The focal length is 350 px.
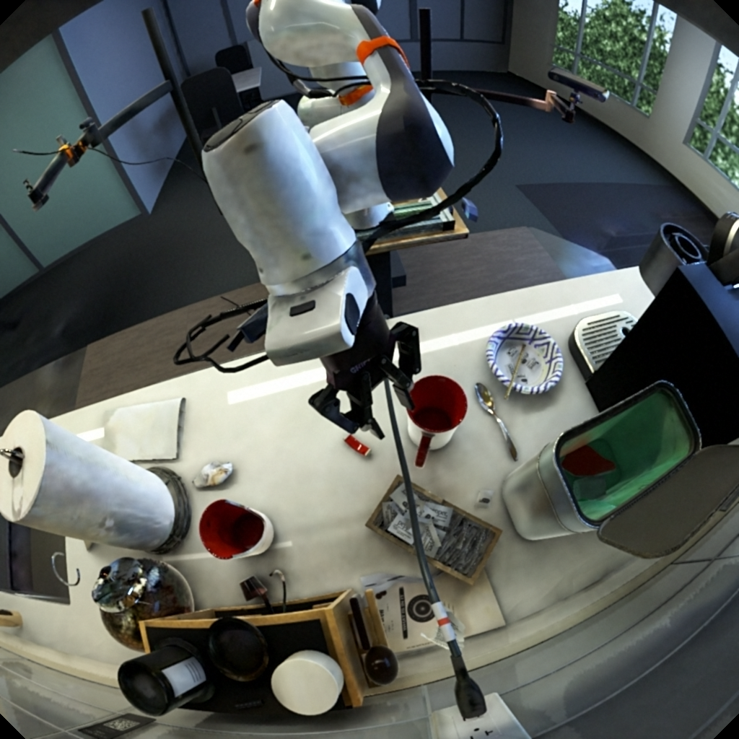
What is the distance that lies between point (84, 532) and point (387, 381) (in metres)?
0.504

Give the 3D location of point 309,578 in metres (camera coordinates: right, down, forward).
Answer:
(-0.094, 0.330, 0.476)

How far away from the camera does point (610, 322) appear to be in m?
0.611

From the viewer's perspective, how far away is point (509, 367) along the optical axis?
0.625 metres

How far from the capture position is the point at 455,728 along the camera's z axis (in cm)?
17.9

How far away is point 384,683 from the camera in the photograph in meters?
0.273

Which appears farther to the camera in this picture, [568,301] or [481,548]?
[568,301]

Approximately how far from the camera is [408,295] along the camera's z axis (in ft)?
6.068

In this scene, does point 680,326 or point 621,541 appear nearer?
point 621,541

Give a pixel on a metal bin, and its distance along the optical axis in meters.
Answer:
(688,483), 0.259 meters

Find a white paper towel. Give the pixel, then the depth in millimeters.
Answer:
[151, 428], 609 millimeters

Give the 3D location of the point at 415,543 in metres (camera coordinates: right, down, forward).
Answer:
(0.047, 0.178, 0.324)

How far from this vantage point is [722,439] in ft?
0.905

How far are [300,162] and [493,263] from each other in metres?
1.962

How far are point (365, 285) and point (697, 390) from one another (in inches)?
17.79

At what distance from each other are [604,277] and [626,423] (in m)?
0.454

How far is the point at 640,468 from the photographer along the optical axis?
43.7 cm

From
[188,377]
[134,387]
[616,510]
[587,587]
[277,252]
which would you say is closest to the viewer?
[277,252]

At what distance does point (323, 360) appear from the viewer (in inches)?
12.83

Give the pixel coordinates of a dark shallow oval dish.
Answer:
[250,659]
